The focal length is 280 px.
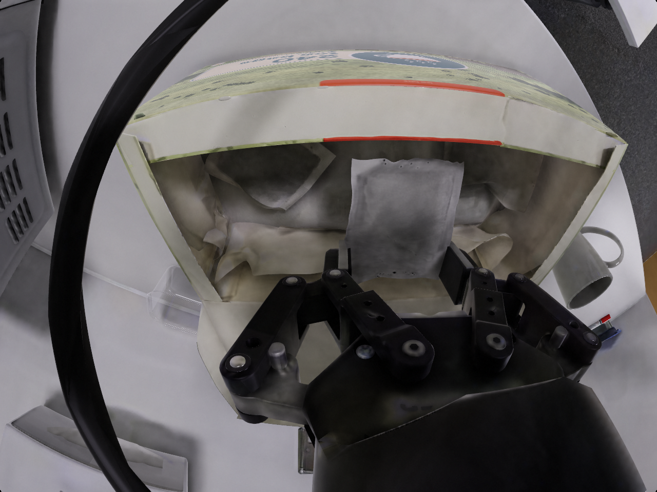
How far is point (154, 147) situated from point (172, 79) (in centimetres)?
13.4

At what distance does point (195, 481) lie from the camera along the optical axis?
0.274 meters

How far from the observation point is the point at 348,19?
15.0cm

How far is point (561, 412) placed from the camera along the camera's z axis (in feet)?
0.094

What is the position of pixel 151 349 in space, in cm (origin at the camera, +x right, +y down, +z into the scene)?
(-28.1, 16.4, 36.7)

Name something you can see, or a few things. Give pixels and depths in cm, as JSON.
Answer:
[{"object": "mug", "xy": [581, 266], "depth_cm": 22.5}, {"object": "tea bag", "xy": [380, 236], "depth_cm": 14.2}]

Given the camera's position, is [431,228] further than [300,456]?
No

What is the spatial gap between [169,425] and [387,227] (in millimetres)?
418

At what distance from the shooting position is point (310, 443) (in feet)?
1.288

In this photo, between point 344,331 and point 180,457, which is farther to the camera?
point 180,457

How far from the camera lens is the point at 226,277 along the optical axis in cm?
19.4

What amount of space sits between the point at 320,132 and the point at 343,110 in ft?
0.037

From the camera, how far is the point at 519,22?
132 millimetres

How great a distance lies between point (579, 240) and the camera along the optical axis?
242 mm

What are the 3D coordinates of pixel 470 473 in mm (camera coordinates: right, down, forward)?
(19, 31, 26)

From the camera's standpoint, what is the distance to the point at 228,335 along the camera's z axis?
202 mm

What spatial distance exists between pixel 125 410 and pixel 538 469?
468mm

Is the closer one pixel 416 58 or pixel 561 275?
pixel 416 58
